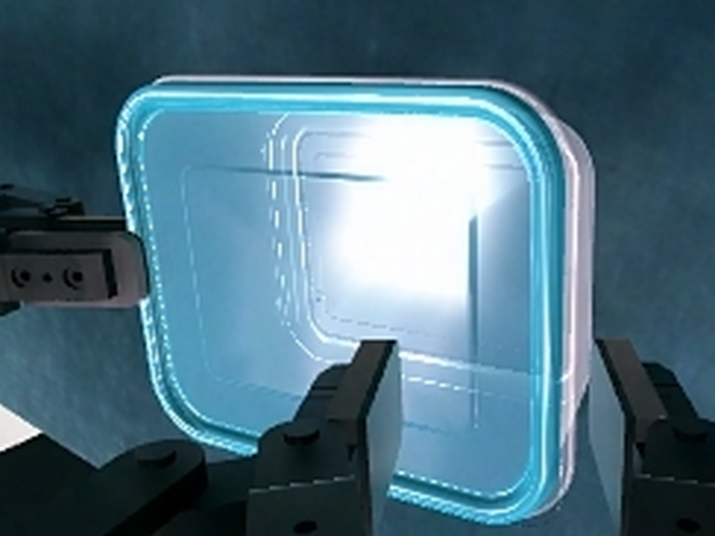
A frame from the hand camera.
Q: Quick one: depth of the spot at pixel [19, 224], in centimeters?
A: about 28.2 centimeters
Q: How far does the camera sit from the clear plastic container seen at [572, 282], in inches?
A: about 7.1 inches
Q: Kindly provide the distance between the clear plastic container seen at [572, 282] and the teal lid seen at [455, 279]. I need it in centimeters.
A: about 2.9 centimeters
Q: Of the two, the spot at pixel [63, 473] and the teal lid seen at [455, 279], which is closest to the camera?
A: the teal lid seen at [455, 279]
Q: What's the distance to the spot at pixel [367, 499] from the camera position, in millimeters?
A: about 124 millimeters
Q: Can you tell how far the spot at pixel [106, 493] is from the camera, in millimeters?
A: about 105 millimeters
